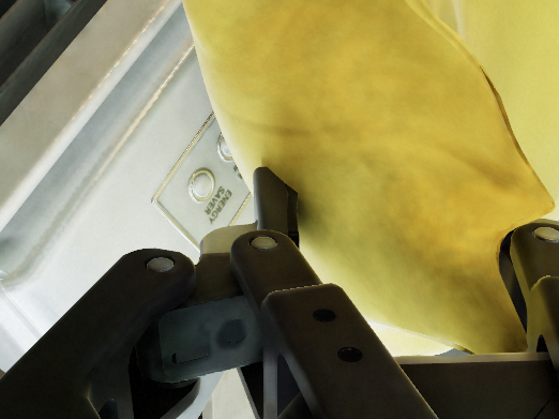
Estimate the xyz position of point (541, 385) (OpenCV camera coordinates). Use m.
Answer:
(0.034, 0.023, 0.097)

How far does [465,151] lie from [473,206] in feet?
0.04

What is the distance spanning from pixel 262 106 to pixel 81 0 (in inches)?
8.33

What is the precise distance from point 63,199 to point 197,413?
211 millimetres

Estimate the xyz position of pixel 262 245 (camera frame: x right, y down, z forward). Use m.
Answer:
(-0.003, 0.006, 0.124)

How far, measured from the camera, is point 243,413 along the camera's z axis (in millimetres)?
932

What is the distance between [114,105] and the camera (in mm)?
309

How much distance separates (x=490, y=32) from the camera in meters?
0.19

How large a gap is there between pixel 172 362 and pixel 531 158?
0.16 m

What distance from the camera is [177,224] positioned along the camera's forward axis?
32.4 centimetres

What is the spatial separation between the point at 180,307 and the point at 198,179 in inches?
8.43

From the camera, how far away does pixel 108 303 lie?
10.9 cm

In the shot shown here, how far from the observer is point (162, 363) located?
122mm

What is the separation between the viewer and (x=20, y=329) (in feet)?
0.93

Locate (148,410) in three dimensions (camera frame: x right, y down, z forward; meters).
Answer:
(-0.022, 0.034, 0.121)

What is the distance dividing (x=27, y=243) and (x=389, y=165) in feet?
0.65

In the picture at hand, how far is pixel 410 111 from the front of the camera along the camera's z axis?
13.0 cm

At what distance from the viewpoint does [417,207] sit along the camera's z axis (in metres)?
0.12
